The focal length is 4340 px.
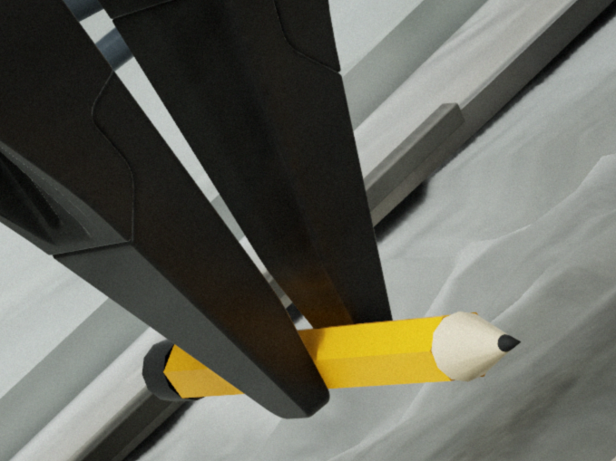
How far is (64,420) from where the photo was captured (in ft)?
2.61

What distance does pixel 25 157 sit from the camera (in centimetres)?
48.8

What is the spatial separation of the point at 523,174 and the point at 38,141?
294mm

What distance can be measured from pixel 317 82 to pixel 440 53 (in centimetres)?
39.3

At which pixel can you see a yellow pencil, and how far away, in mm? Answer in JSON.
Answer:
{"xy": [390, 349], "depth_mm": 496}

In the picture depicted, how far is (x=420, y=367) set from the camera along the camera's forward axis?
49.1 cm

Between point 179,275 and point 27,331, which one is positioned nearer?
point 179,275

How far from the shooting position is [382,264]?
0.77 meters

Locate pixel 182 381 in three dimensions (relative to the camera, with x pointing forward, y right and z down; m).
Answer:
(0.559, -0.016, 0.020)

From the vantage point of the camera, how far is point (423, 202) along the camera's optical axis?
814 millimetres

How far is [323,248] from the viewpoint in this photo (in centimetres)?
51.3

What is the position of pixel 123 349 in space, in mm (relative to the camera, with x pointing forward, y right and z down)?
(822, -35, 23)

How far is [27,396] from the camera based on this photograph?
0.80 meters

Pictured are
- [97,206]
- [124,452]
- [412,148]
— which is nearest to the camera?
[97,206]

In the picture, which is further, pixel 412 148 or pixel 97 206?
pixel 412 148

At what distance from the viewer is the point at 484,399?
2.025 feet

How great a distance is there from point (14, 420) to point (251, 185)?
28.6 centimetres

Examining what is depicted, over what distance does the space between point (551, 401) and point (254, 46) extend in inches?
4.35
